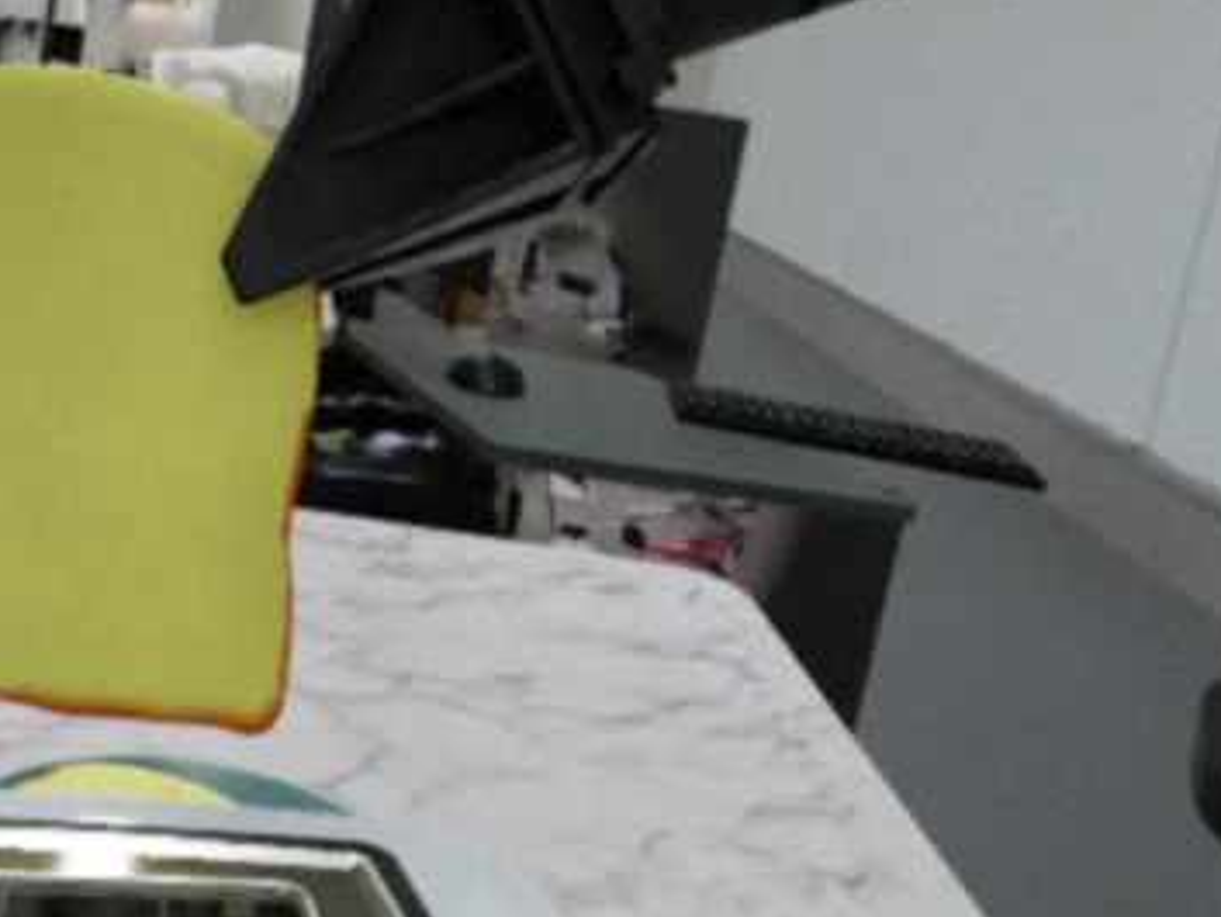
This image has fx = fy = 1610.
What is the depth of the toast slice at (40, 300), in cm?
32.9
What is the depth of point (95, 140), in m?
0.343
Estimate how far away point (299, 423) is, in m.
0.332
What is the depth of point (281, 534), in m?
0.325
